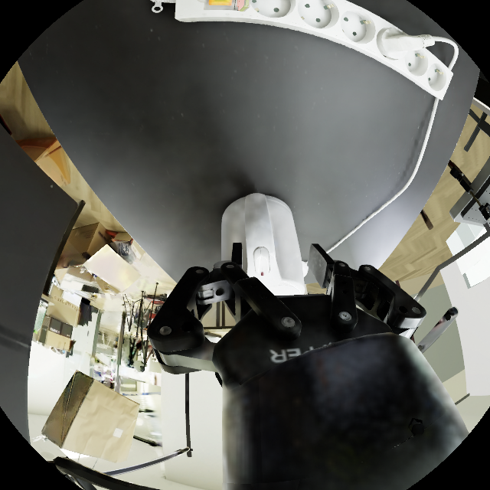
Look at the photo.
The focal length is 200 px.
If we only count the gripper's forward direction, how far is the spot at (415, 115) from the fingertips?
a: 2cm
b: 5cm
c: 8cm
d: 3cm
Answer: c
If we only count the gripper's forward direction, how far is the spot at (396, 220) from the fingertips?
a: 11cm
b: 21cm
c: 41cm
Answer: b
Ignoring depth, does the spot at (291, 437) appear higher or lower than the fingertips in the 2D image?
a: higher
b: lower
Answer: b
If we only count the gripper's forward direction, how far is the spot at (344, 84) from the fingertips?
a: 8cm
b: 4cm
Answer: a
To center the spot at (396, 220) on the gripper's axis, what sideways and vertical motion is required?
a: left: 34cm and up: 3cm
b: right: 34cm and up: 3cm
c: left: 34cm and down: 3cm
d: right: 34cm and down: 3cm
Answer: d
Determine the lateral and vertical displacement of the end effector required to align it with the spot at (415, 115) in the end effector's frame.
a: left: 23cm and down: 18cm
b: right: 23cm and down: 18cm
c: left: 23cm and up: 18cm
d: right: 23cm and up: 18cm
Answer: d
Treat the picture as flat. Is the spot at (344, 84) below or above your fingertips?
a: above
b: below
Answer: a
